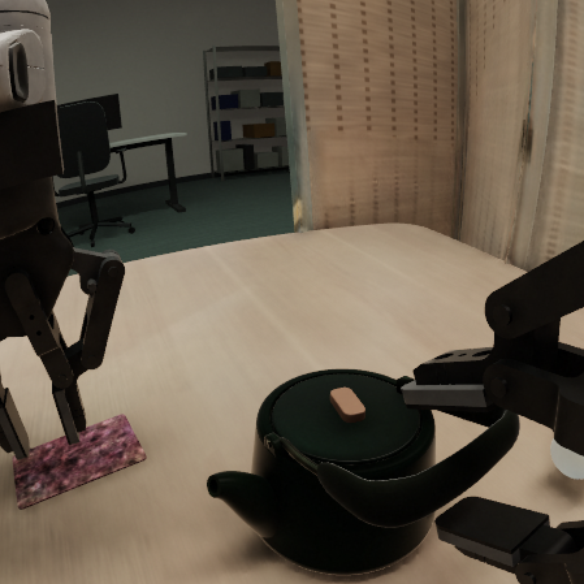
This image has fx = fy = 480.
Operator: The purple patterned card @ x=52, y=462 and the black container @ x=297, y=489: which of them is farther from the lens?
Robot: The purple patterned card.
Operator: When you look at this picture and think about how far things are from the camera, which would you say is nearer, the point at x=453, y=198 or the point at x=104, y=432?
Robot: The point at x=104, y=432.
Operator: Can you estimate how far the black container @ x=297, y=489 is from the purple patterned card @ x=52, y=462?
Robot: Approximately 6.9 in.
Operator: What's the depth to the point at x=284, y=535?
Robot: Approximately 7.2 in.
